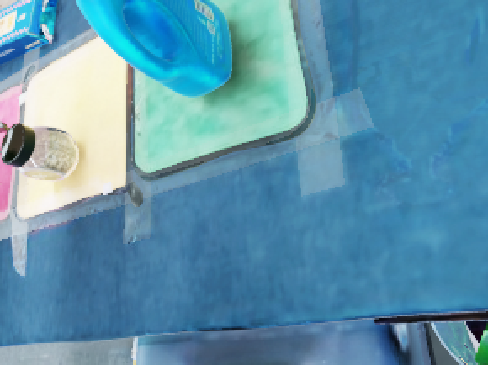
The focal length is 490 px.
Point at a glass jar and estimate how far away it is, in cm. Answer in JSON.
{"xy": [47, 150], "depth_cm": 73.1}
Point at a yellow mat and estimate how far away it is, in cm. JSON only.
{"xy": [115, 91], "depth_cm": 77.9}
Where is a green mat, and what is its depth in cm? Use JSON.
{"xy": [286, 4], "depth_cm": 61.1}
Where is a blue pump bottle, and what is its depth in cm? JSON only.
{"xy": [150, 4], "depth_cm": 52.7}
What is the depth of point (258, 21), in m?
0.64
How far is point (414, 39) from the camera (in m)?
0.51
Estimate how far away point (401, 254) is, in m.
0.46
